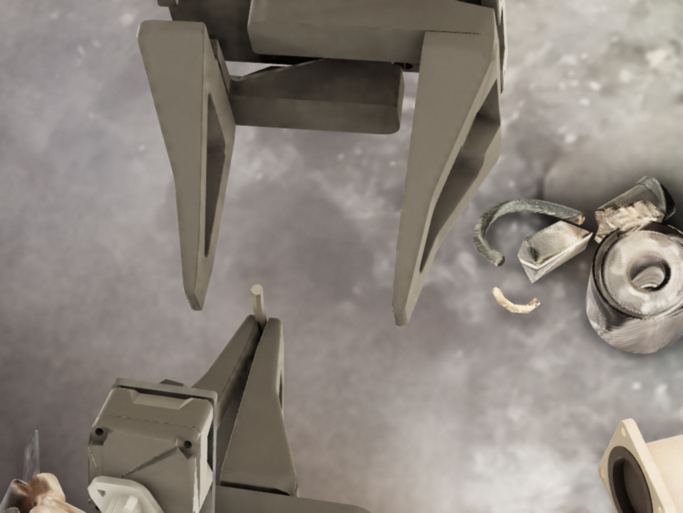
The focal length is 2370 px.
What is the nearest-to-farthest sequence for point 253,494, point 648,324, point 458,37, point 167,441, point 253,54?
point 167,441, point 253,494, point 458,37, point 253,54, point 648,324

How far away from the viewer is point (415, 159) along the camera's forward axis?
2.184 ft

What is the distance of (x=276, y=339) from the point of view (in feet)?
2.212

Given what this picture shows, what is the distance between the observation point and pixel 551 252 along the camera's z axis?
93.0 cm

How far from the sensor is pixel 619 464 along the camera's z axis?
897 millimetres

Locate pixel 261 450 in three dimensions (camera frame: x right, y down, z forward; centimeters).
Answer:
(-2.1, 5.2, 63.0)

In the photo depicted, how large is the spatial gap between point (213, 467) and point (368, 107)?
0.181m

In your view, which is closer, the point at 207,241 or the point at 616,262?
the point at 207,241

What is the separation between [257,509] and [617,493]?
313 millimetres

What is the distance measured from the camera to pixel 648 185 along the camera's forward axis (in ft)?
3.122

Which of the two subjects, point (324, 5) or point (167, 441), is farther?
point (324, 5)

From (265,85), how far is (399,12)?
6.3 cm

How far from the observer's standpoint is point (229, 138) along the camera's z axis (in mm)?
726

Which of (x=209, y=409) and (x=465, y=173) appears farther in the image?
(x=465, y=173)

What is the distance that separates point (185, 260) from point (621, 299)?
28.5 cm

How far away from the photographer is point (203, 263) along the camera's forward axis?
68.3cm

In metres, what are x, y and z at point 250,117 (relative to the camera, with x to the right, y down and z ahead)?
(-0.028, -0.043, 0.733)

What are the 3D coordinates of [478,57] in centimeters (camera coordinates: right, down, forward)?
(3.8, -5.6, 66.5)

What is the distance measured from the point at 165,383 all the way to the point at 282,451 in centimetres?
6.8

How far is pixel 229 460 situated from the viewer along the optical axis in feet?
2.052

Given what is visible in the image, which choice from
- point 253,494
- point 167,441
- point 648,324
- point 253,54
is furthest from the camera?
point 648,324

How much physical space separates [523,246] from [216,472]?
0.294 meters

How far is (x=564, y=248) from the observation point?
0.930 meters
